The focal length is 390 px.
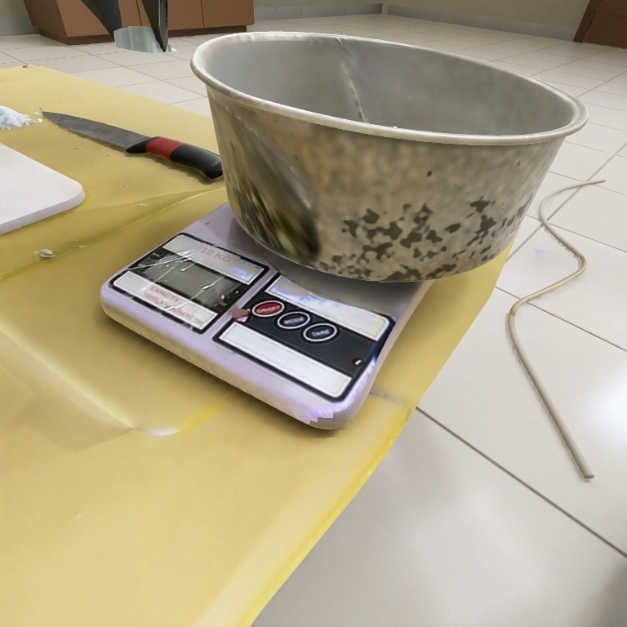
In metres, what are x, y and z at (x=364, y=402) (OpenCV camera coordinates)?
(0.024, 0.042, 0.186)

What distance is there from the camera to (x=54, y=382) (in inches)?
7.32

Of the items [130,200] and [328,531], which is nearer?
[130,200]

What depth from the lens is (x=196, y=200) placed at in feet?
1.076

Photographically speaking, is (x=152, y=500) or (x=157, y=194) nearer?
(x=152, y=500)

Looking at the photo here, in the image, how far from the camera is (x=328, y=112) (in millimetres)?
303

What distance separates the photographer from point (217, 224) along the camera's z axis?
9.95 inches

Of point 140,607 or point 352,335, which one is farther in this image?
point 352,335

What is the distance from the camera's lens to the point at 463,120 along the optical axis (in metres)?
0.280

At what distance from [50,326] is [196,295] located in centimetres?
8.3

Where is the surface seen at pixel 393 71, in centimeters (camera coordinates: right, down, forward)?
(5.9, -17.7, 28.6)

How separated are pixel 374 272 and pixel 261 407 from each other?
0.272 feet

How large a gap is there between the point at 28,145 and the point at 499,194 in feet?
1.481

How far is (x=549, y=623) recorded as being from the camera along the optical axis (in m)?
0.318

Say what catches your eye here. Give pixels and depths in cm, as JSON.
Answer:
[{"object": "beige cable", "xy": [576, 453], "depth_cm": 42.3}, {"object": "metal pot", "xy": [322, 105], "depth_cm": 29.9}, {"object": "knife", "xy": [146, 145], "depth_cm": 38.8}]

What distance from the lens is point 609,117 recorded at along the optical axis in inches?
58.29

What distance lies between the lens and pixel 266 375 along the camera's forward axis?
17.4 cm

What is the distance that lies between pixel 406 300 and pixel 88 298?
0.604ft
